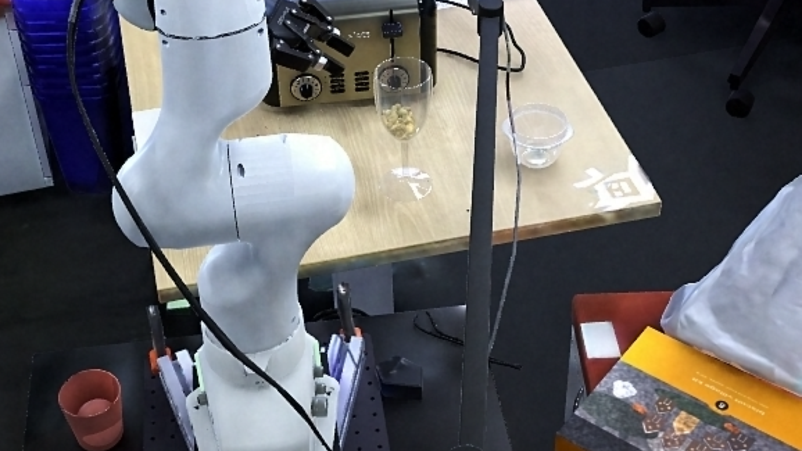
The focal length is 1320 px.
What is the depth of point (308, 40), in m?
1.818
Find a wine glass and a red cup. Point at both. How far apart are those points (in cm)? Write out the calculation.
Wine glass: pixel (397, 106), depth ~ 183.3 cm
Red cup: pixel (70, 401), depth ~ 165.9 cm
Gap across the image ~ 56.9 cm
Depth gap = 183.3 - 165.9 = 17.4 cm
Total distance = sqrt(gap across the image**2 + depth gap**2) = sqrt(56.9**2 + 17.4**2) = 59.5 cm
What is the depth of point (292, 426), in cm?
148.5
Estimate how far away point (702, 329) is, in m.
1.840
